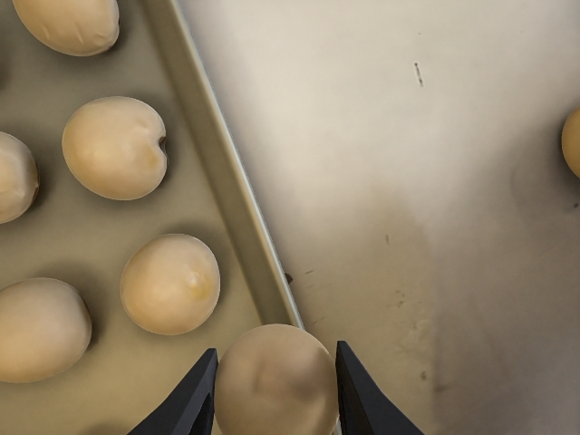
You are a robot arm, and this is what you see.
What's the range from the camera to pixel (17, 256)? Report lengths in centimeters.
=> Depth: 21.0 centimeters.
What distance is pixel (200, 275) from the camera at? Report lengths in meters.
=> Close to 0.178 meters.
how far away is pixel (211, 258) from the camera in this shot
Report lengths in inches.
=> Around 7.4 inches.
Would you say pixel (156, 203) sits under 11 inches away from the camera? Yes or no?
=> yes
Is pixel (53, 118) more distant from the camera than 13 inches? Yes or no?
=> no
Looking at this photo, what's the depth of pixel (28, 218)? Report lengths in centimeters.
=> Around 21.1 centimeters.
